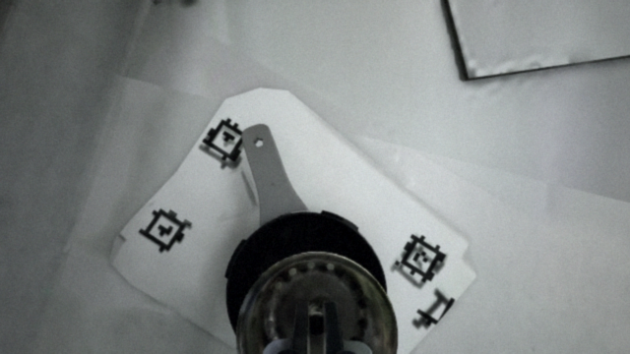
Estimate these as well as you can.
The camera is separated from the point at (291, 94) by 278 millimetres.
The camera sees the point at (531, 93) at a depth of 284 millimetres.
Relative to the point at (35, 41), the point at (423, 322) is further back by 62 millimetres.
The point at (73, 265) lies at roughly 263 millimetres from the camera.
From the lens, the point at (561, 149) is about 279 millimetres away.
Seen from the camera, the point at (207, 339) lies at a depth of 258 millimetres.
